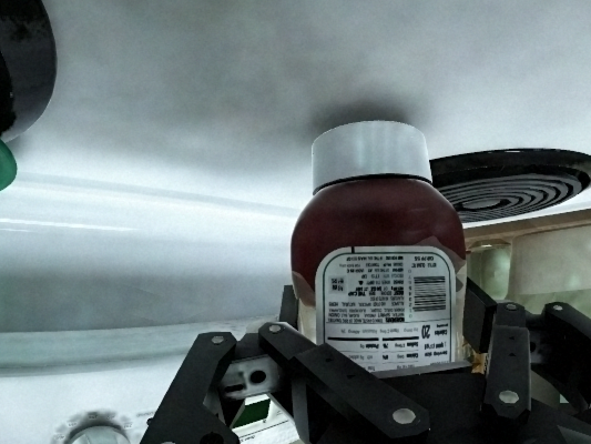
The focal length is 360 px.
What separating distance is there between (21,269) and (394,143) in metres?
0.255

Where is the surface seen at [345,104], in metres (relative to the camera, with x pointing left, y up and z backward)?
(-0.020, 0.047, -0.138)

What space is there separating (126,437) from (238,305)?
167mm

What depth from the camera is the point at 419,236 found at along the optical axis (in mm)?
129

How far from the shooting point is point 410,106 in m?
0.139

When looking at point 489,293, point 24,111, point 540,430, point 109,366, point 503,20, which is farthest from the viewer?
point 489,293

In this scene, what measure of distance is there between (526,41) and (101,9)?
0.410ft

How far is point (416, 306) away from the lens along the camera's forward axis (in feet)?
0.407

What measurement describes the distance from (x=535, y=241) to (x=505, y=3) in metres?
0.644

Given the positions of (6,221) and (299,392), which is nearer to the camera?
(299,392)

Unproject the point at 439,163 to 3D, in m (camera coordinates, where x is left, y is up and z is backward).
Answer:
(-0.086, 0.035, -0.203)

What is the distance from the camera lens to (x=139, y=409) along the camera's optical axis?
21.1 centimetres

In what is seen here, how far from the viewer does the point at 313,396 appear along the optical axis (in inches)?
3.51

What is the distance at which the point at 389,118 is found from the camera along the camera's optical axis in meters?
0.150

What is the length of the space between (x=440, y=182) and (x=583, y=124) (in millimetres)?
110

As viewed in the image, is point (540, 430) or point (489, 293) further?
point (489, 293)

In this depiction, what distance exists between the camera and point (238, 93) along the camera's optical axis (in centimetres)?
12.6

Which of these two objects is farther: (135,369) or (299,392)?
(135,369)

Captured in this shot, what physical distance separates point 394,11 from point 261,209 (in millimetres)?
237

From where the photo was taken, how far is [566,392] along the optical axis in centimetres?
9.1

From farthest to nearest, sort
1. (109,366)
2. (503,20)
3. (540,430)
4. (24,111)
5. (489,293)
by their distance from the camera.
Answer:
(489,293) → (109,366) → (24,111) → (503,20) → (540,430)

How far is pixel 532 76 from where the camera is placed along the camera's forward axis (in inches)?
4.31

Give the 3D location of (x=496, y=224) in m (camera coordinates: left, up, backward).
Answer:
(-0.383, -0.003, -0.618)
